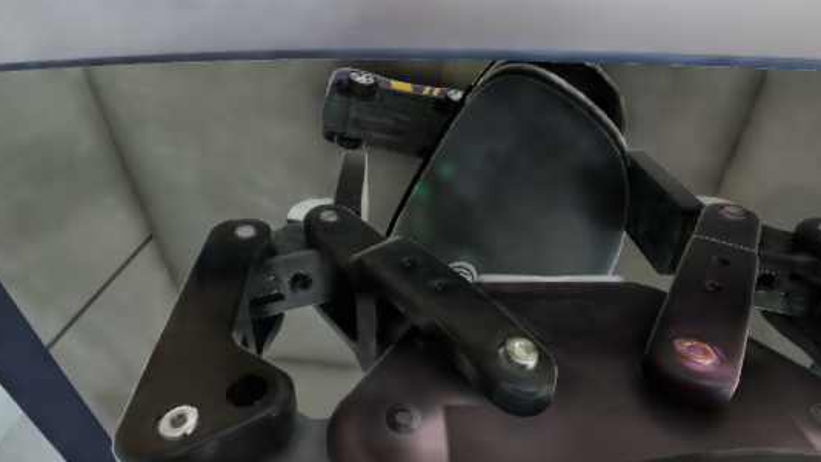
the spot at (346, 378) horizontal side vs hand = left
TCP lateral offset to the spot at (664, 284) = right 113 mm
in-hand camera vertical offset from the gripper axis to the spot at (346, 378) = down 204 mm
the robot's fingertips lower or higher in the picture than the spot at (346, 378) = higher
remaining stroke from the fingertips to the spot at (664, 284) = 51 mm
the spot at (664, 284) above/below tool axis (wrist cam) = down 95 mm
